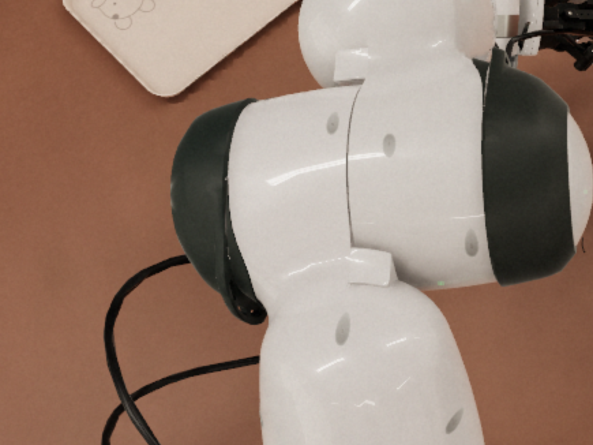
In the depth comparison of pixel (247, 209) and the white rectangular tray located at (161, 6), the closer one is pixel (247, 209).
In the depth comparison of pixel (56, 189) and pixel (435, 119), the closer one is pixel (435, 119).
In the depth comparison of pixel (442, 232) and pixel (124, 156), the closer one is pixel (442, 232).
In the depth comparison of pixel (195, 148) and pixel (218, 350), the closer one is pixel (195, 148).
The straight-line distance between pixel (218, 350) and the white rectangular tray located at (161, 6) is 44.6 centimeters.
